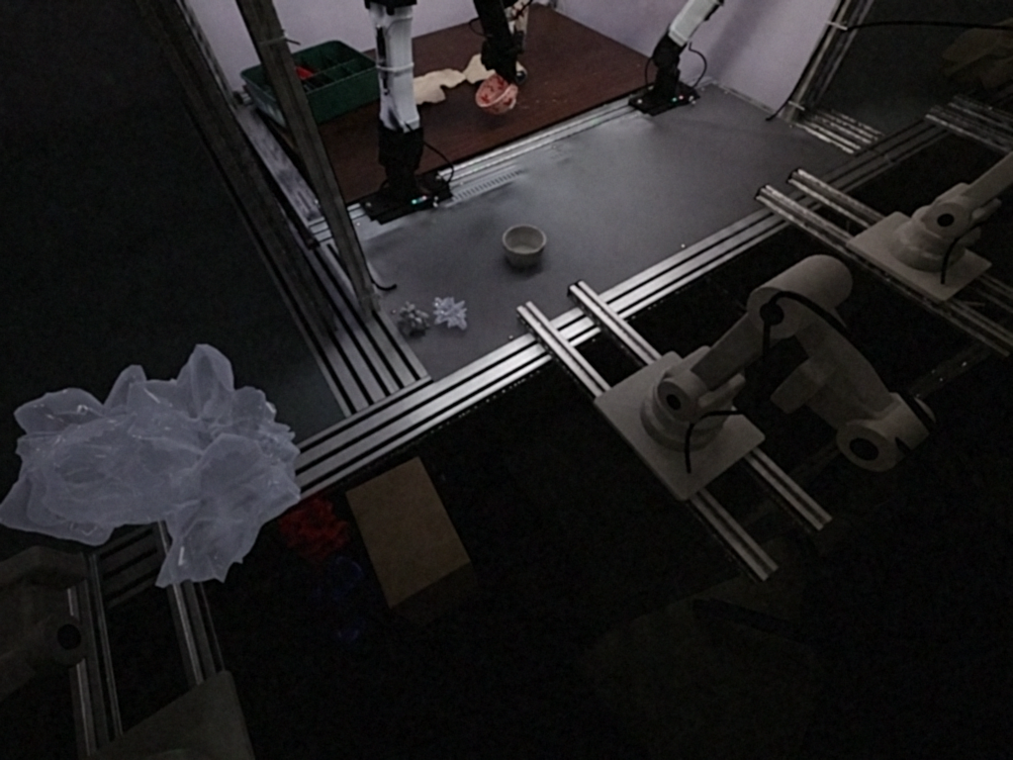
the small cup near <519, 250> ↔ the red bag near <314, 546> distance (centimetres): 64.6
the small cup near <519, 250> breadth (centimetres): 7.9
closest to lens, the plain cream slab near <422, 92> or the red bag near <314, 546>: red bag
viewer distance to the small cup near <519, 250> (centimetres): 91.5
